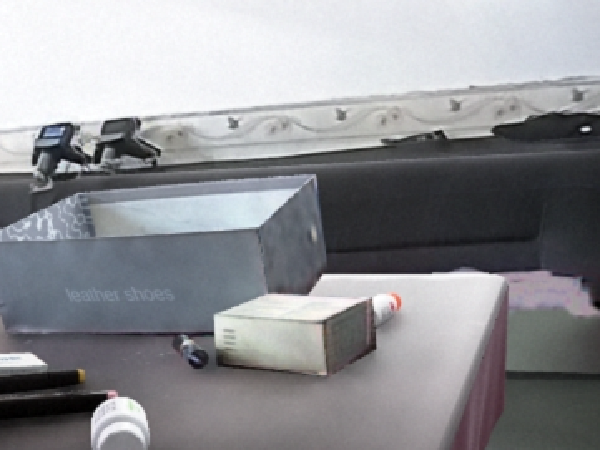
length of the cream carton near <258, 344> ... 5.2 in
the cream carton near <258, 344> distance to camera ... 24.8 in
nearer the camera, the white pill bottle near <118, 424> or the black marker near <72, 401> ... The white pill bottle
